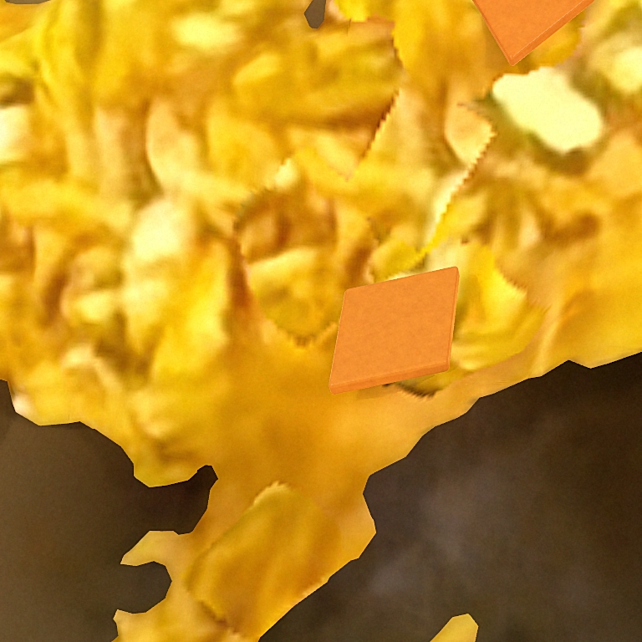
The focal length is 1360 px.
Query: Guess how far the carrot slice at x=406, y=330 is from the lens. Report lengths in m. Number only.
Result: 0.38
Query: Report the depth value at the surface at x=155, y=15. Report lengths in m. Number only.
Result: 0.41
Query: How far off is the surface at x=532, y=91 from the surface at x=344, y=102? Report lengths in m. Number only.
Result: 0.06
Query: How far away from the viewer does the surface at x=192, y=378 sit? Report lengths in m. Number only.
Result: 0.39
